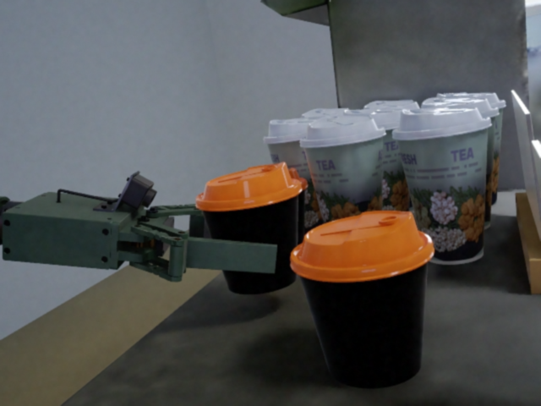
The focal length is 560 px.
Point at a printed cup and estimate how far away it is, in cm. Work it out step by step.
Location: (433, 191)
Edge pixels: (412, 204), (485, 194)
Apparent span = sqrt((485 - 412)^2 + (204 - 194)^2) = 74 px
Real span: about 6.8 cm
Distance = focal length * real span / apparent span = 560 * 6.8 / 74 = 51.5 cm
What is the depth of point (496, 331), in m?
0.41
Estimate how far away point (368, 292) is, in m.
0.33
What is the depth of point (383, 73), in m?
0.82
